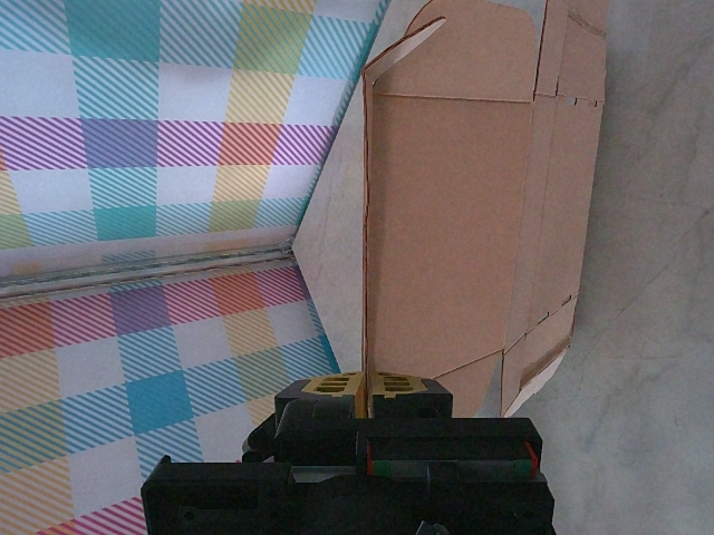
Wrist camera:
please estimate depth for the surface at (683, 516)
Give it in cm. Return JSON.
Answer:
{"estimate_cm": 33.9}
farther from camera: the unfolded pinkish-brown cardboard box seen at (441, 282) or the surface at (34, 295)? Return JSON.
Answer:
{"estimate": "surface at (34, 295)"}
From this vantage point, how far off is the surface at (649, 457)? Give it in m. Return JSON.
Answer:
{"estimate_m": 0.355}
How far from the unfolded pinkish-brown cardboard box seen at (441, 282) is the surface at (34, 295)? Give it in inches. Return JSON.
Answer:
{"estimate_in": 31.7}
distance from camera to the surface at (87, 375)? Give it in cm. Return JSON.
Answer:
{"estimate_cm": 75.1}
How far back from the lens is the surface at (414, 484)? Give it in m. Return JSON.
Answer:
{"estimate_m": 0.111}
